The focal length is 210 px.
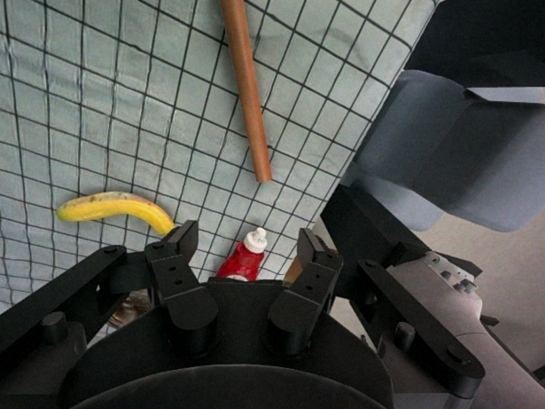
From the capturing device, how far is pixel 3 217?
1.142ft

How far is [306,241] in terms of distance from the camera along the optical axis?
0.442 ft

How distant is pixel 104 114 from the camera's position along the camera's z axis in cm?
28.5

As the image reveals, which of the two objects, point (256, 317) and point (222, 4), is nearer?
point (256, 317)

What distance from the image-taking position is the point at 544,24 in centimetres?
29.6

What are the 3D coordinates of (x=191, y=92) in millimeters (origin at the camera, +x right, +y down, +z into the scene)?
(-109, -151, 280)

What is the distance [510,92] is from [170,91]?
3.065 ft

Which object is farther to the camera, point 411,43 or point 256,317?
point 411,43

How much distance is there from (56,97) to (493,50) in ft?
2.200

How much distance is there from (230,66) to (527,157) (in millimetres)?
481

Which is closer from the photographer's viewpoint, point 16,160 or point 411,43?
point 411,43

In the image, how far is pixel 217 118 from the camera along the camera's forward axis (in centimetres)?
29.8

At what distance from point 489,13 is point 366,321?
594mm

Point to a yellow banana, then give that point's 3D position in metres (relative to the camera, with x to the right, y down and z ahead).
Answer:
(108, 207), at (-0.255, 0.003, 0.323)

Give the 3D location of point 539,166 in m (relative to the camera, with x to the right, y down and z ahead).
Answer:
(0.440, -0.064, 0.350)

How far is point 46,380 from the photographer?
0.052 metres

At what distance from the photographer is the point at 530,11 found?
0.316 m

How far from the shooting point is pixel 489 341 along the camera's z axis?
1.027 feet

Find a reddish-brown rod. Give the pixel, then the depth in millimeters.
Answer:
[250, 100], 266 millimeters
